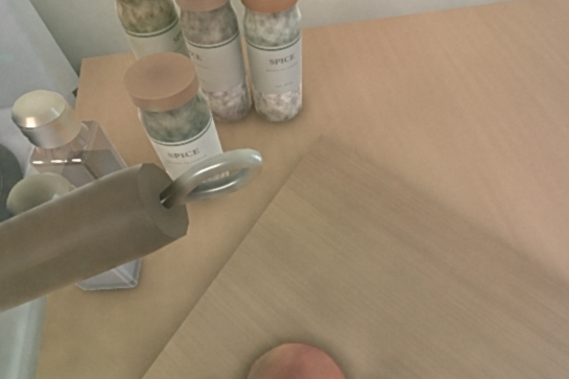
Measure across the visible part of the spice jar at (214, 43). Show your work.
Real size ~ 4.6 cm
Edge pixels: (187, 50), (241, 37)
Size in pixels = sqrt((241 - 187)**2 + (50 - 37)**2) = 56 px
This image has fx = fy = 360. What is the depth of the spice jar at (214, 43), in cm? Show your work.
Depth = focal length * real size / size in pixels = 360 * 4.6 / 56 = 29.6 cm
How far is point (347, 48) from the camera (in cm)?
41.1
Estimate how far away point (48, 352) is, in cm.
25.0
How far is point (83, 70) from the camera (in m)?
0.401
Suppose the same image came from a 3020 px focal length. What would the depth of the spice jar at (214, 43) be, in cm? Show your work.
Depth = focal length * real size / size in pixels = 3020 * 4.6 / 56 = 248.1 cm
